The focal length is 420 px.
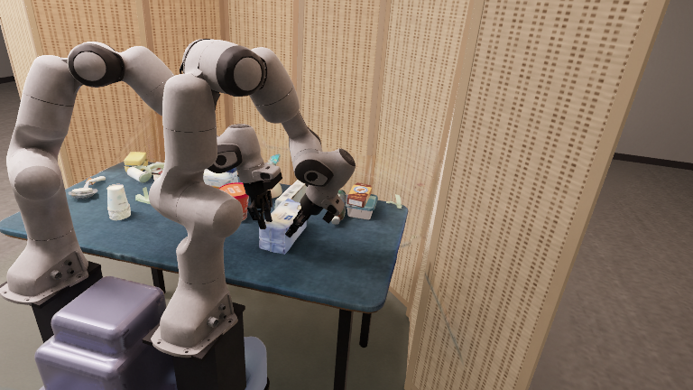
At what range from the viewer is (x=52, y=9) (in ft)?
6.779

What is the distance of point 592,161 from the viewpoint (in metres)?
0.992

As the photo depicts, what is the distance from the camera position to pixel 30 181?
1.020 m

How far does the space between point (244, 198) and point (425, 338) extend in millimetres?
904

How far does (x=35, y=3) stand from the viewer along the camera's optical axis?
205.0 centimetres

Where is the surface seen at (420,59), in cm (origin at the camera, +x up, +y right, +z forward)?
(63.0, 34.1, 194.9)

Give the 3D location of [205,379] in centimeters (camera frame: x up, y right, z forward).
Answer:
(-50.6, -38.7, 115.1)

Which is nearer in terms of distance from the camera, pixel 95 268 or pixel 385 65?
pixel 95 268

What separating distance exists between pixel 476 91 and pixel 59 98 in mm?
1129

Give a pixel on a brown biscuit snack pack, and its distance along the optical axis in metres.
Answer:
(355, 197), 1.666 metres

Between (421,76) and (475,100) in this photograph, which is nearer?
(475,100)

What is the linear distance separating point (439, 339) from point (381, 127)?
1.136 metres

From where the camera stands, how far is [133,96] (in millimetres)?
2264

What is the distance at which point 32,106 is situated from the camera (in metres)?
1.034

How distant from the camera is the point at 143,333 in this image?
1.127 metres

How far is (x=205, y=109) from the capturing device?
0.880 m

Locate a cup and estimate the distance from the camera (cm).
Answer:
(115, 201), 151.9 cm

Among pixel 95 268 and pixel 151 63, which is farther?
pixel 95 268

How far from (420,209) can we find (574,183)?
1.089 metres
